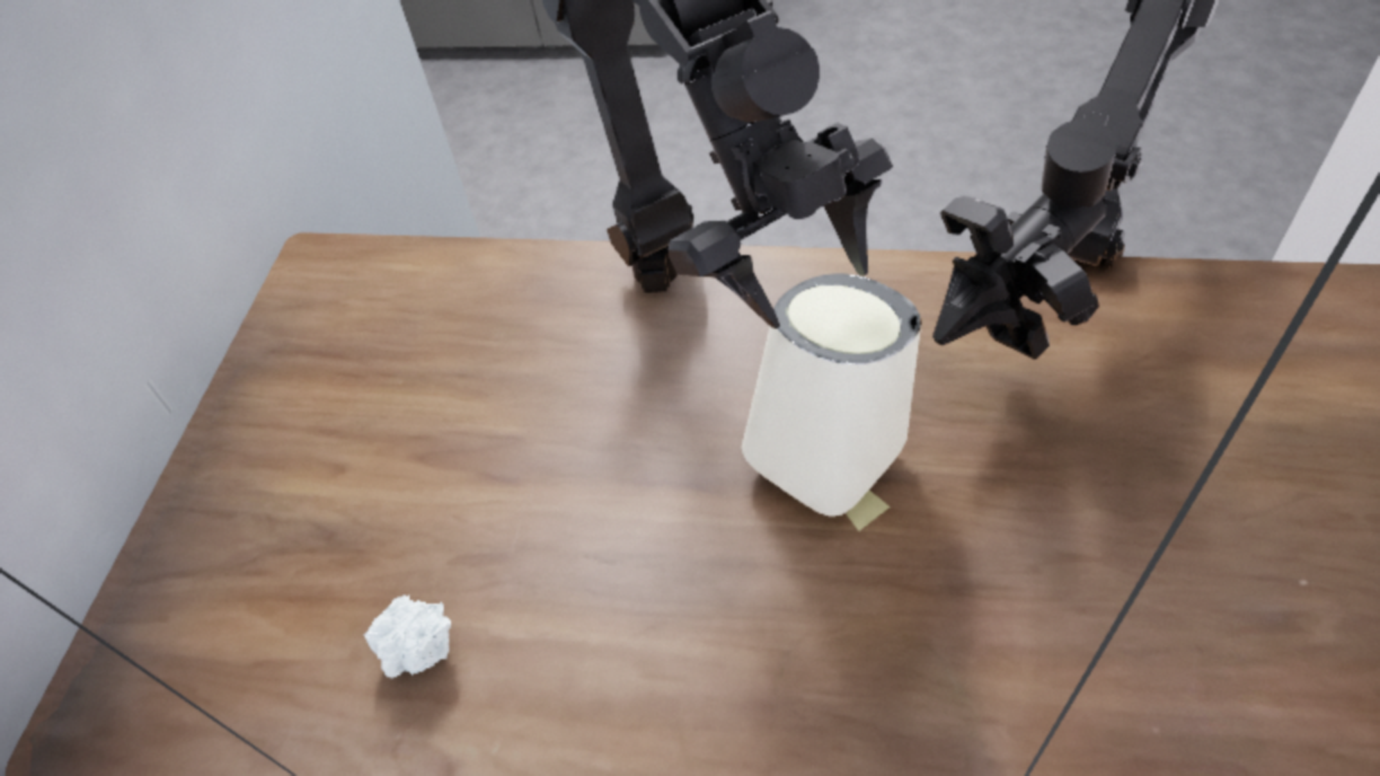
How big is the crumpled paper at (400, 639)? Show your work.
True span ≈ 6.3 cm
Edge pixels: (376, 653), (441, 616)
Apparent span = √((441 − 376)² + (653 − 616)²) = 75 px
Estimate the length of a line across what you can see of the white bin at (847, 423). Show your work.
True span ≈ 14.8 cm
Edge pixels: (758, 378), (908, 414)
Apparent span = √((908 − 758)² + (414 − 378)²) = 154 px
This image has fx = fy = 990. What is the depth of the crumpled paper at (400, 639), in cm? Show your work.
Distance from the camera = focal length × true span ÷ apparent span = 990 × 6.3 ÷ 75 = 83.2 cm
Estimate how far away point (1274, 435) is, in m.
0.975
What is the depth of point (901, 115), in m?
2.465
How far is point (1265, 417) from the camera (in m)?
0.989
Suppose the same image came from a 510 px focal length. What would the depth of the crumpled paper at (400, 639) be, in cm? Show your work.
Distance from the camera = focal length × true span ÷ apparent span = 510 × 6.3 ÷ 75 = 42.8 cm
